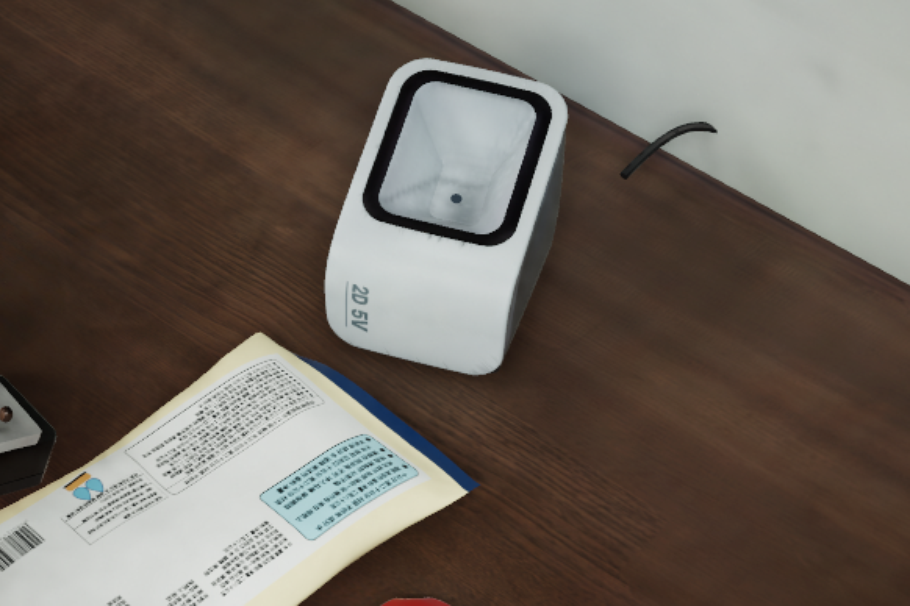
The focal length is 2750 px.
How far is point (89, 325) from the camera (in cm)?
126.8
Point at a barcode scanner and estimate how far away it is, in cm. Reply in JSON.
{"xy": [412, 278], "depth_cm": 123.1}
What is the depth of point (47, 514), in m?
1.143
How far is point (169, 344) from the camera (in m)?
1.262
